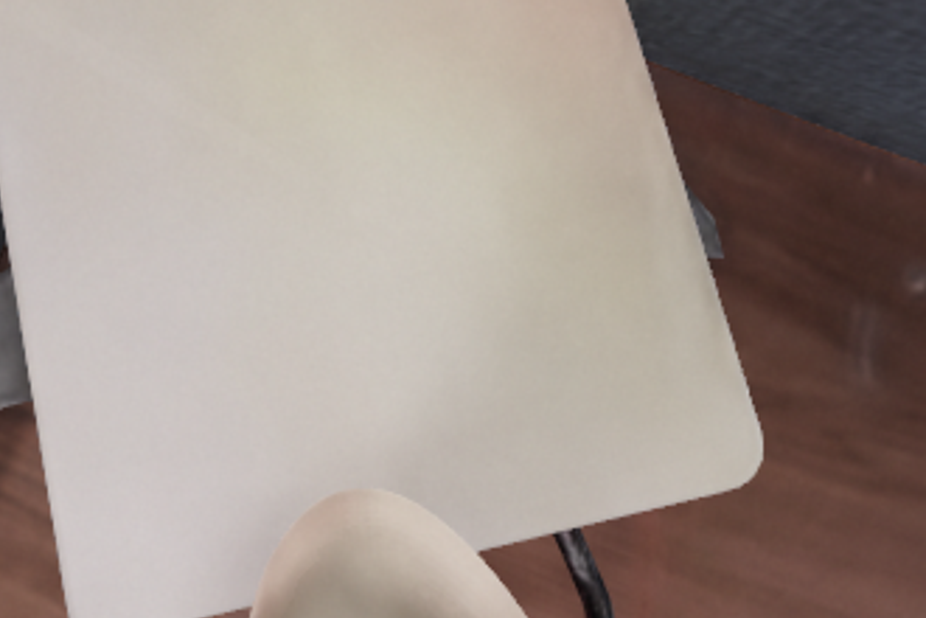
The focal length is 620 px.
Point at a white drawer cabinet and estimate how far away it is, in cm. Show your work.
Location: (228, 248)
Opposite edges: (19, 314), (673, 157)
Size in the image = √((673 − 19)² + (314 − 157)²) = 673 px
Actual size ≈ 14.5 cm
Distance from the camera = focal length × actual size ÷ size in the image = 620 × 14.5 ÷ 673 = 13.4 cm
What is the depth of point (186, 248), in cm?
13.2
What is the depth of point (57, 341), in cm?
12.9
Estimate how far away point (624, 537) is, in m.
0.219
